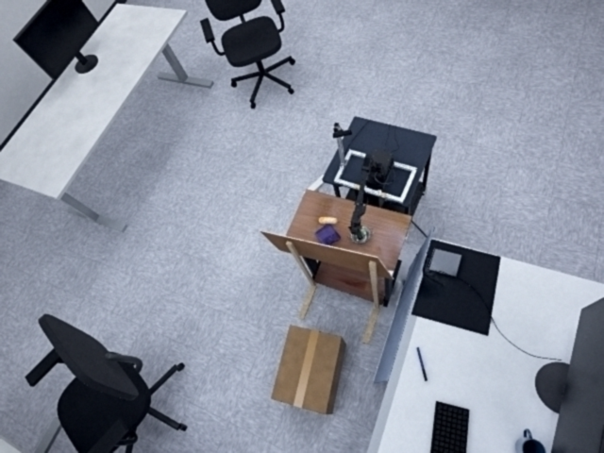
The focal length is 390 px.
is the purple cloth @ column 325, row 234 nearer to camera compared to the keyboard @ column 448, row 442
No.
which is nearer, the desk mat @ column 446, row 307 or the carton @ column 318, row 376
Answer in a sentence.
The desk mat is in front.
At what distance from the camera does the grey rectangular box @ column 440, row 258 appear? Roughly is fine. Tell me briefly.
Approximately 1.8 metres.
How far from the camera would you say the surface at column 587, row 349 is? Roughly is fine. Answer in a sentence.
I'd say 1.3 metres.
How far is the surface at column 167, row 378 from me, looking through this camera? Roughly is fine. Answer in a sentence.
It's 2.5 metres away.
